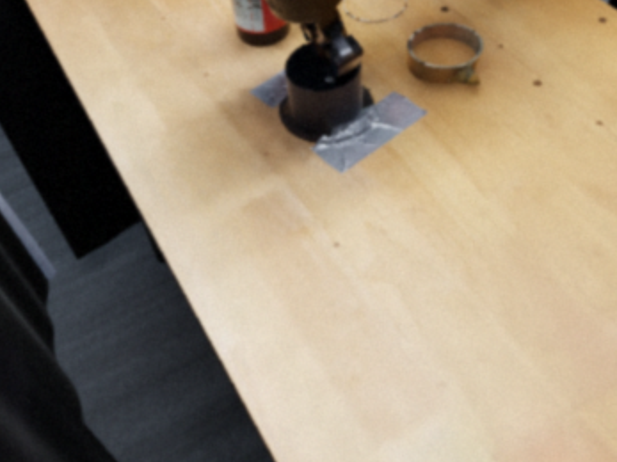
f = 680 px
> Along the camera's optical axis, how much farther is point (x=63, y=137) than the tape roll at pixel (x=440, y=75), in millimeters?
558
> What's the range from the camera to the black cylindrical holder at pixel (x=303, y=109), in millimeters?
717
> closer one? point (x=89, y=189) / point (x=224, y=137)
point (x=224, y=137)
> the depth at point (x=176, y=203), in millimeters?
694
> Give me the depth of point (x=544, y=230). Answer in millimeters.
660
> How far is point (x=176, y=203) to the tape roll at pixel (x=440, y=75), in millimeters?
321
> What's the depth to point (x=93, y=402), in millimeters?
1471
